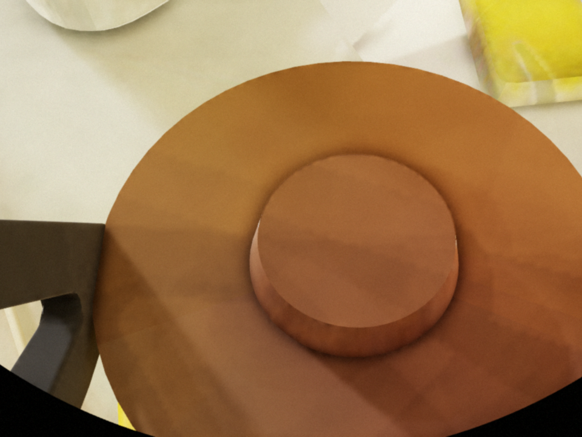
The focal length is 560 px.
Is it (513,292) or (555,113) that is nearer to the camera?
(513,292)

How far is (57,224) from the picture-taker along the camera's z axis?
7.5cm

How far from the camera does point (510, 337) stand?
0.271 ft

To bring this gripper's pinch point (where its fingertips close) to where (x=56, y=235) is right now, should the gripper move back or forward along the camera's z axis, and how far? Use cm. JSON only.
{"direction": "back", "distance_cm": 2.1}

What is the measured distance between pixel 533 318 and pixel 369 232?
0.028 m

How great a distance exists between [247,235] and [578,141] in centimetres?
32.4

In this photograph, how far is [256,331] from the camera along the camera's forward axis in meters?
0.084

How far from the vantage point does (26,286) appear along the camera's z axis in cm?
6.7

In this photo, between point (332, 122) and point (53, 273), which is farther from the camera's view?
point (332, 122)

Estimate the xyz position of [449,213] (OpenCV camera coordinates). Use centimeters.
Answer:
(2.3, -0.1, 8.3)

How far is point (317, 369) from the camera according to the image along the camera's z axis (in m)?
0.082

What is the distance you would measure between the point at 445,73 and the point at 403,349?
32.6 centimetres

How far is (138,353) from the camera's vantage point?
0.084 m

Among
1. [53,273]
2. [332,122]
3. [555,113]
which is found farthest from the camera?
[555,113]

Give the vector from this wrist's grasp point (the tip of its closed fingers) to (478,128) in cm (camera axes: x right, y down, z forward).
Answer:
(2.2, -2.3, 0.2)

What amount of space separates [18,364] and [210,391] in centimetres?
2.6

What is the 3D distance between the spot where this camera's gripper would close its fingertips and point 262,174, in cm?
2.1

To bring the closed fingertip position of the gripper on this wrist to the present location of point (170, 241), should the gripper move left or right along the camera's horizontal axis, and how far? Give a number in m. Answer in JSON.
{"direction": "left", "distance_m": 0.029}

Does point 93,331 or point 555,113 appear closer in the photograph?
point 93,331

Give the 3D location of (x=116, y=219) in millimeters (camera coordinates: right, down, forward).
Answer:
(-29, 0, 93)

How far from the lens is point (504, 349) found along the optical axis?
3.22 inches

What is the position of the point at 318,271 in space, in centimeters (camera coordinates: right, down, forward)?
(0.4, 0.7, 8.0)

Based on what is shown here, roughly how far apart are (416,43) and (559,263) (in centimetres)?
32.8

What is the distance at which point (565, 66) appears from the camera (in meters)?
0.342

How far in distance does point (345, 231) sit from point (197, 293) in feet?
0.081

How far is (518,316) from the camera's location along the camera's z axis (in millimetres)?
84

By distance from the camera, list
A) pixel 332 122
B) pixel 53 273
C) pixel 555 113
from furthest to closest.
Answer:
pixel 555 113 → pixel 332 122 → pixel 53 273
